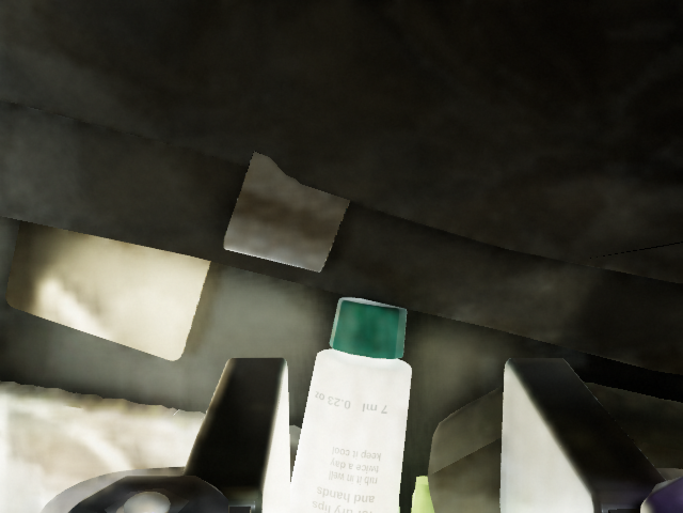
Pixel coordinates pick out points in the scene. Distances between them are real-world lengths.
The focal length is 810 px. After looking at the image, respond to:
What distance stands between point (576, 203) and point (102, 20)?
0.220 feet

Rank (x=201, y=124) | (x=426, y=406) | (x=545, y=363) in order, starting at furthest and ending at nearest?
(x=426, y=406)
(x=201, y=124)
(x=545, y=363)

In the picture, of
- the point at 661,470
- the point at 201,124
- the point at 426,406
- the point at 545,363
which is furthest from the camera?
the point at 426,406

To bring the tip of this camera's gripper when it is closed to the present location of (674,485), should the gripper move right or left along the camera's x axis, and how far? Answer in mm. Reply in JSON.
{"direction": "right", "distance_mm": 18}

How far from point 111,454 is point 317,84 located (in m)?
0.075

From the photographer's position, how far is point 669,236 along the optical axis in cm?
10.2

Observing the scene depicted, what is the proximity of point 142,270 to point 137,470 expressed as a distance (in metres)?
0.067

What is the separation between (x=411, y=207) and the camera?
11.2 cm

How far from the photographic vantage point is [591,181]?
0.097 meters

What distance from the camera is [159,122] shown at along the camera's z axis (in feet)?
0.388

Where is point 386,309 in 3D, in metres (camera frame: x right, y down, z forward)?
(0.007, 0.008, 0.126)

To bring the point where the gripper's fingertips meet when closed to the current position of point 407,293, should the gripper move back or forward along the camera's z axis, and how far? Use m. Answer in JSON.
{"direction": "forward", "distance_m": 0.022}

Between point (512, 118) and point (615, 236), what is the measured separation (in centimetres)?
2.1

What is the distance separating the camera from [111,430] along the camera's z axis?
0.460 ft

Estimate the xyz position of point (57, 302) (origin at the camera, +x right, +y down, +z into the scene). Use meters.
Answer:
(-0.049, 0.008, 0.141)

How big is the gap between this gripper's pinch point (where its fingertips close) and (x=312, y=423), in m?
0.027

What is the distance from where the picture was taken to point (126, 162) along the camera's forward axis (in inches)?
4.85

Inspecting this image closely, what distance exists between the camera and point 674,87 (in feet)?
0.293

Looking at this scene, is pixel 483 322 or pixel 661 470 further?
pixel 483 322

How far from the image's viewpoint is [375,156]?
11.0cm

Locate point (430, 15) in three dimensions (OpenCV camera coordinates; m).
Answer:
(0.010, -0.028, 0.096)

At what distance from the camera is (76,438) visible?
141 millimetres

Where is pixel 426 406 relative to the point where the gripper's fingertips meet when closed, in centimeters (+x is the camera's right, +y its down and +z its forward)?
(0.8, 0.3, 3.9)

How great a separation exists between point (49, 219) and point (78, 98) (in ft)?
0.075

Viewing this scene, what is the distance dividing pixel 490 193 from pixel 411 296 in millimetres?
27

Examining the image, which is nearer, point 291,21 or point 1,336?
point 291,21

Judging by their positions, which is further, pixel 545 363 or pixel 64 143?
pixel 64 143
